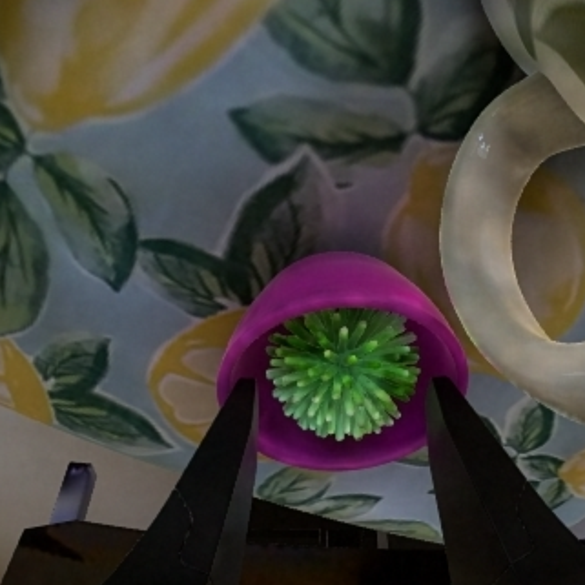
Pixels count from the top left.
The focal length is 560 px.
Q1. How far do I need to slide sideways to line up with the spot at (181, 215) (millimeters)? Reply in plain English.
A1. 40 mm to the left, approximately.

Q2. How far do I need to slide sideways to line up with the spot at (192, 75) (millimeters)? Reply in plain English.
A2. 34 mm to the left, approximately.

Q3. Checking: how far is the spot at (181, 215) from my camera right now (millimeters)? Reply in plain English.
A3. Close to 137 mm.

